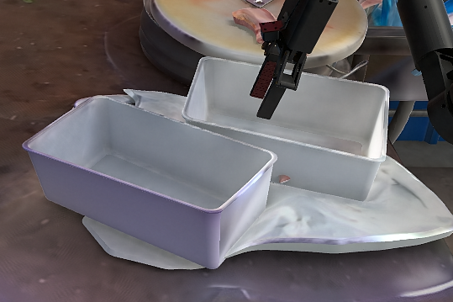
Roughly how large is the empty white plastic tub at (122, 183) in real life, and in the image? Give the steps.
Real size ≈ 36.1 cm
Opposite edges: (28, 139), (258, 216)
Apparent size = sqrt((258 - 28)^2 + (216 - 139)^2) = 243 px
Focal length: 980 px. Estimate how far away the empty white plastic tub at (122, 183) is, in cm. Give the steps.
Distance from the camera = focal length * real size / apparent size = 980 * 36.1 / 243 = 145.6 cm
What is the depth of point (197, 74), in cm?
166.1
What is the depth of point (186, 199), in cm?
153.1
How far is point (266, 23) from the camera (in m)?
1.493
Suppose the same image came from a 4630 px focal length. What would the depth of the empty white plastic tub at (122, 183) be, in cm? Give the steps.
Distance from the camera = focal length * real size / apparent size = 4630 * 36.1 / 243 = 687.8 cm
